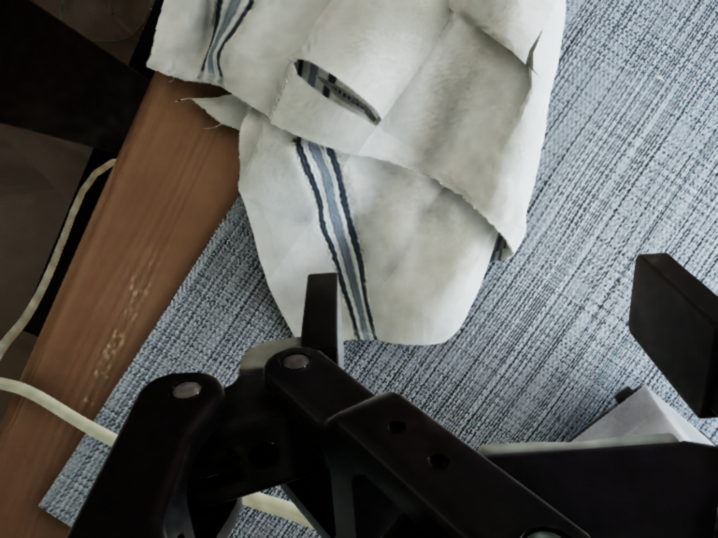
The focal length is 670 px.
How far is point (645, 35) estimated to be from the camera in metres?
0.35

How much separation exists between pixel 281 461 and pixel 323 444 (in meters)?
0.02

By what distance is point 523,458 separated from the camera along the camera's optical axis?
0.316ft

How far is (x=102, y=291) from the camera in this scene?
36.5 cm

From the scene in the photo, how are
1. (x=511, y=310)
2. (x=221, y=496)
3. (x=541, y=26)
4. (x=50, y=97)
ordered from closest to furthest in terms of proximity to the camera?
(x=221, y=496) → (x=541, y=26) → (x=511, y=310) → (x=50, y=97)

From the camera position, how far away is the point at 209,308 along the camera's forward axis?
1.193 feet

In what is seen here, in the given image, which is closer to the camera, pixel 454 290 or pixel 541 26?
pixel 541 26

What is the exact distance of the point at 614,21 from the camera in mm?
355

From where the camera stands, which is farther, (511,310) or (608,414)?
(511,310)

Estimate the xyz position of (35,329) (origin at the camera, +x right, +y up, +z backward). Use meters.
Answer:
(-0.423, -0.079, -0.880)

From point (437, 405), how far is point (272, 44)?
207 mm

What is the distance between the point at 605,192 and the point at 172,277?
0.24 meters

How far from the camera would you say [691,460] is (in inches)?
3.70

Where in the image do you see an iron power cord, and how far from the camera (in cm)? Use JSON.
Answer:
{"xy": [28, 313], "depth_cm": 44.5}

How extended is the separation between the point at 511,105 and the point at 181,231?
0.18 metres

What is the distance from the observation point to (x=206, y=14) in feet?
1.11

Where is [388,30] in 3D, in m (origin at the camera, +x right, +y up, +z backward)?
(0.013, 0.104, -0.293)

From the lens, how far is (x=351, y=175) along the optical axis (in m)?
0.32
